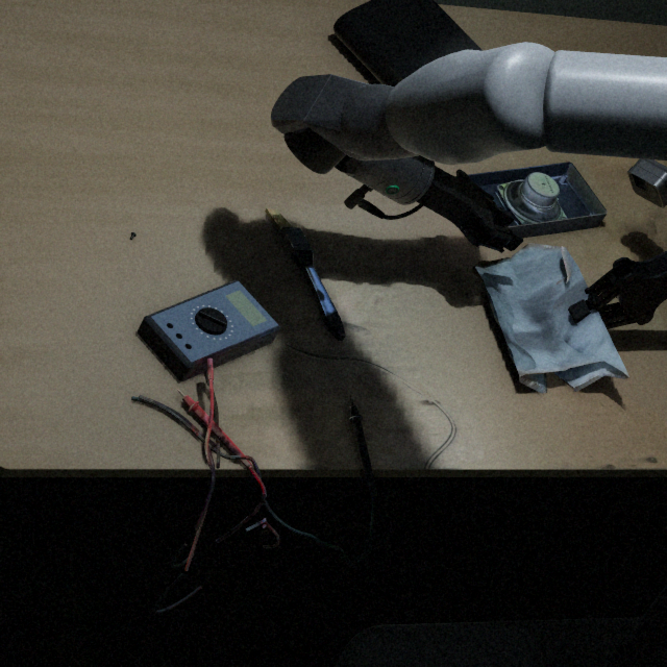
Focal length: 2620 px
Question: So how far away from us is the grey cloth located at (571, 348) in this picture (meters)?
Answer: 2.63 m

Question: Using depth, how far is the black test probe located at (354, 417) from point (142, 129) (meters)?
Answer: 0.40 m

Question: Range to the black test probe located at (354, 417) (meters)?
Answer: 2.46 m

Question: What's the depth to the paint brush located at (302, 249) (meters)?
Answer: 2.59 m

Question: Determine whether the round speaker located at (523, 198) is located at a distance greater than 5 m from the camera. True or false?
Answer: False

Question: How far is point (590, 174) from where the picture was taken (meters)?
Answer: 2.87 m

Question: Looking at this photo, is point (145, 145) farther from the camera than point (571, 637)? True or false?
Answer: False

